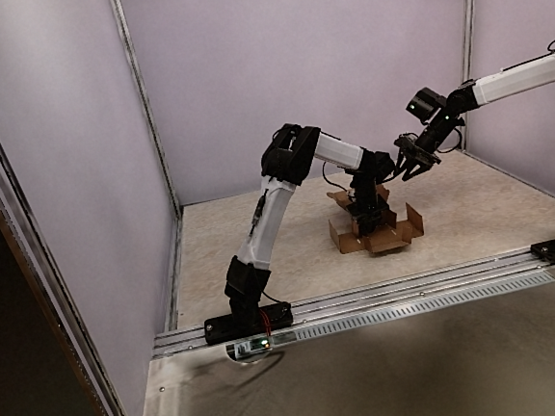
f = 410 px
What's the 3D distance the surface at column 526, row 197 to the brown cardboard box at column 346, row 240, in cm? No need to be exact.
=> Approximately 56 centimeters.
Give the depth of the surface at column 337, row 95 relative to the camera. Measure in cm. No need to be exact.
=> Close to 156 centimeters.
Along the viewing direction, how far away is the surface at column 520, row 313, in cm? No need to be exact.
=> Maybe 85 centimeters.
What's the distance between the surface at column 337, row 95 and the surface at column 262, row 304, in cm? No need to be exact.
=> Approximately 91 centimeters.
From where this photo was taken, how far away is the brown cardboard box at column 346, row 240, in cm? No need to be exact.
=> Roughly 118 centimeters.
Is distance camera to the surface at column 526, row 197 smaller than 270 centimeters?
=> yep
